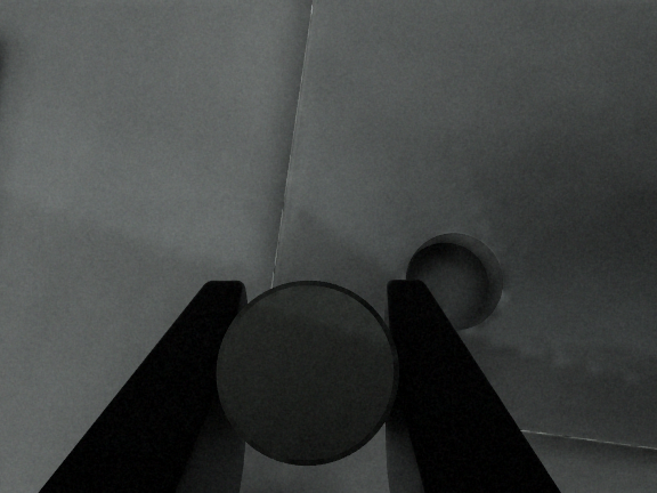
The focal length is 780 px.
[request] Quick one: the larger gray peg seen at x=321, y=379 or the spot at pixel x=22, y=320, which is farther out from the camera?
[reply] The spot at pixel x=22, y=320
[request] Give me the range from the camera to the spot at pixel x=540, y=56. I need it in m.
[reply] 0.139 m
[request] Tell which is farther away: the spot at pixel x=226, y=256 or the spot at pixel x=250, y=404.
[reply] The spot at pixel x=226, y=256
